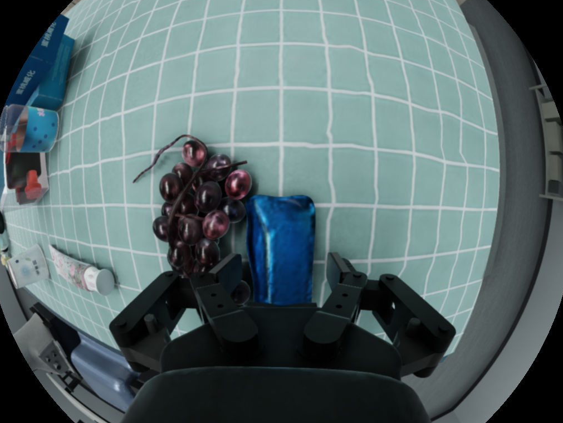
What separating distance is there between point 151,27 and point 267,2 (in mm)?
134

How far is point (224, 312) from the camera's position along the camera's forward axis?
0.067 metres

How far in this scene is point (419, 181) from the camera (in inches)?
6.02

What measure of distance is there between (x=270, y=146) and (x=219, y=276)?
0.101 m

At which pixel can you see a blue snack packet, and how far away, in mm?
(274, 246), 149 mm

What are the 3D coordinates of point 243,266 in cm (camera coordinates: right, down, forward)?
(-3.3, 4.7, 16.7)

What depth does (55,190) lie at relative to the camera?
161 millimetres

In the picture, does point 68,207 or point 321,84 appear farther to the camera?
point 68,207

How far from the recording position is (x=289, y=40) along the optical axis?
0.442 ft

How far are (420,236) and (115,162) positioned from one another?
0.309 metres

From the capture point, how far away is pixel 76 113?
0.143 m

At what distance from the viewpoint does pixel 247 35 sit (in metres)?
0.134

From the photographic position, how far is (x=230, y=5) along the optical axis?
0.414 feet

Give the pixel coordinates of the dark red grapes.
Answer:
(181,218)

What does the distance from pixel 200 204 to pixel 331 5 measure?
22.7cm

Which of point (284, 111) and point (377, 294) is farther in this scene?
point (284, 111)

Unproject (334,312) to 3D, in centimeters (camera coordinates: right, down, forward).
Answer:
(2.0, 3.7, 6.7)

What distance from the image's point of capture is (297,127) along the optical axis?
149 mm

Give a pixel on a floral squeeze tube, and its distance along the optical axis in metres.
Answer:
(70,273), 0.146 metres
